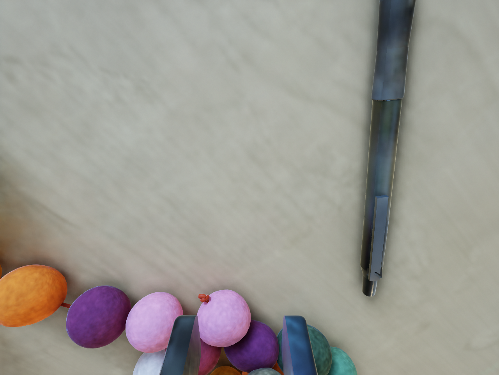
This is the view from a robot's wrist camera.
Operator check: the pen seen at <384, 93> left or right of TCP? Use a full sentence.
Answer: In the photo, the pen seen at <384, 93> is found to the right of the gripper.
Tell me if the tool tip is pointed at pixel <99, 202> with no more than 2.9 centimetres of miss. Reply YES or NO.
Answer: NO.
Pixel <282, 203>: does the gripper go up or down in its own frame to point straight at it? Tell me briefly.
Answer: The gripper should go up.
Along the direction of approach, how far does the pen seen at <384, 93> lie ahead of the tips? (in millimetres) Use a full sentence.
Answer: In the gripper's forward direction, the gap from the tips to the pen seen at <384, 93> measures 30 millimetres.
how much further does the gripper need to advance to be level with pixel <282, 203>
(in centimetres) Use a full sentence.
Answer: Along where the gripper points, the separation between its tips and pixel <282, 203> is 3.8 centimetres.
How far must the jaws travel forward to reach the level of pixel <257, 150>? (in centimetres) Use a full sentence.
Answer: In the pointing direction, the distance still to close between the jaws and pixel <257, 150> is 3.8 centimetres.
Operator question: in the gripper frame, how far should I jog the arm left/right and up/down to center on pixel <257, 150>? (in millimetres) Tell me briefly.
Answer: You'd move 6 millimetres to the right and 57 millimetres up.
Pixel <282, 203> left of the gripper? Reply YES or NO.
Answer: NO.
